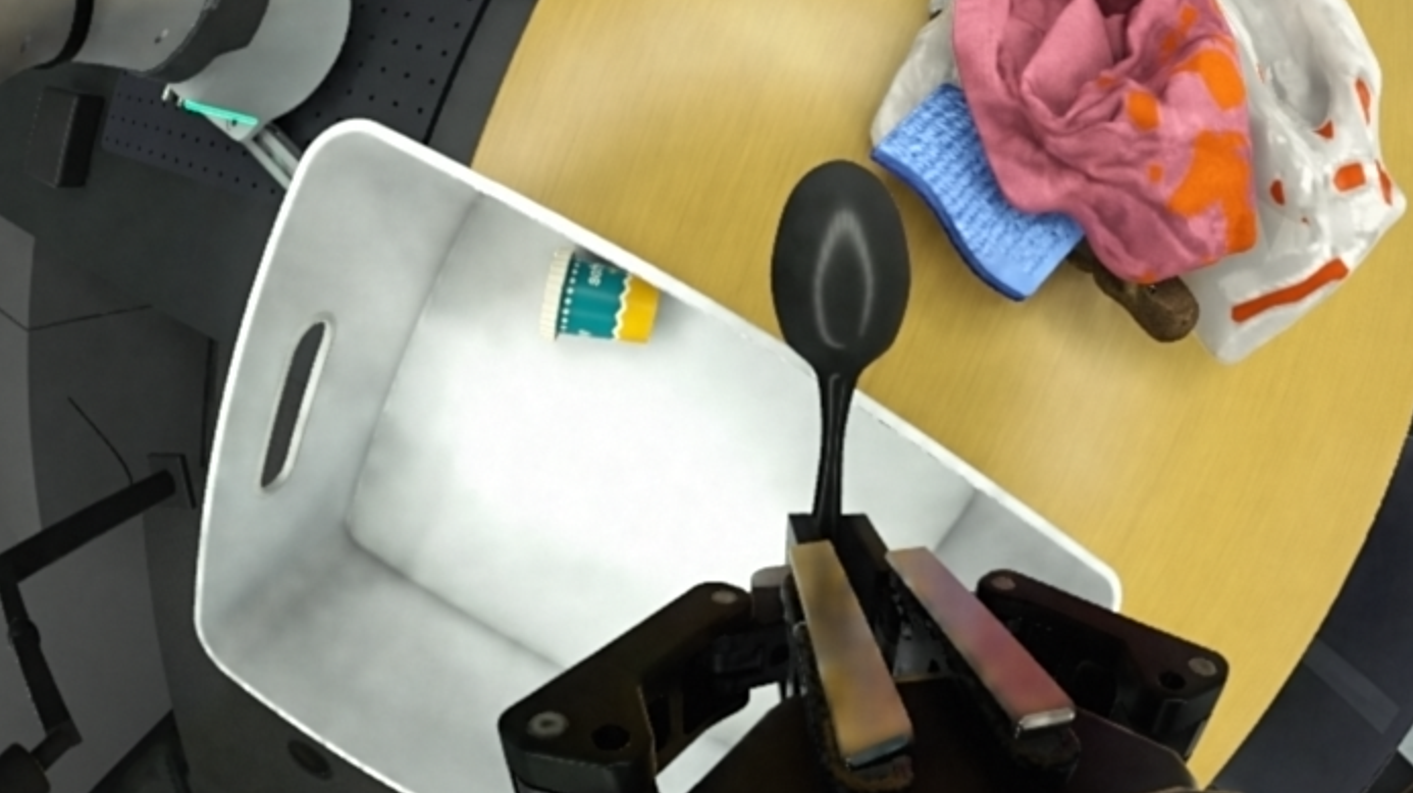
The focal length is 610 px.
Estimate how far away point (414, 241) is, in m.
0.285
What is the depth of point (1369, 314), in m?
0.313
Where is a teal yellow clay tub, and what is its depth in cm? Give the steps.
Location: (618, 304)
Endpoints: (560, 295), (654, 313)
Span in the image = sqrt((654 - 560)**2 + (313 - 295)**2) = 96 px
Physical span ~ 4.9 cm
Depth = focal length * physical span / span in the image = 610 * 4.9 / 96 = 31.1 cm
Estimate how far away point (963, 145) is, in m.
0.269
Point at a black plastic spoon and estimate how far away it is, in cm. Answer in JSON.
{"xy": [816, 278], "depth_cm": 13.9}
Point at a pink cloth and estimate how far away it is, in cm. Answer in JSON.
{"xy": [1077, 64], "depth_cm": 21.6}
